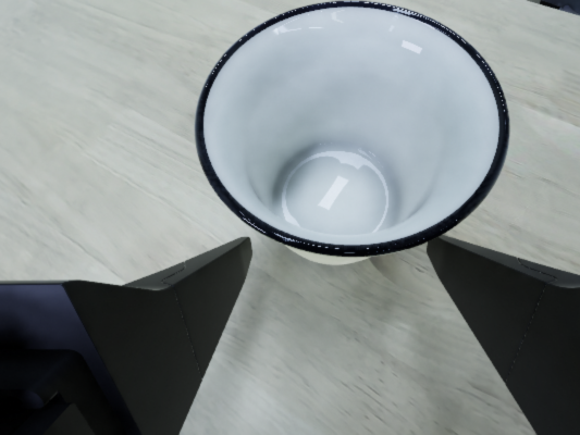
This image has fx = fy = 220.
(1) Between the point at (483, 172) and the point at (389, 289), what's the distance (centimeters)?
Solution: 9.1 cm
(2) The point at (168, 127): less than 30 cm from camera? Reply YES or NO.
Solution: YES
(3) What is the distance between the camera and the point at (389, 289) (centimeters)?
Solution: 12.7 cm
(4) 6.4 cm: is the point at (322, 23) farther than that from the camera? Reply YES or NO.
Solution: YES
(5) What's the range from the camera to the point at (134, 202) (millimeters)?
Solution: 171 mm
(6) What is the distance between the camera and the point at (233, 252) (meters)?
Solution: 0.093 m
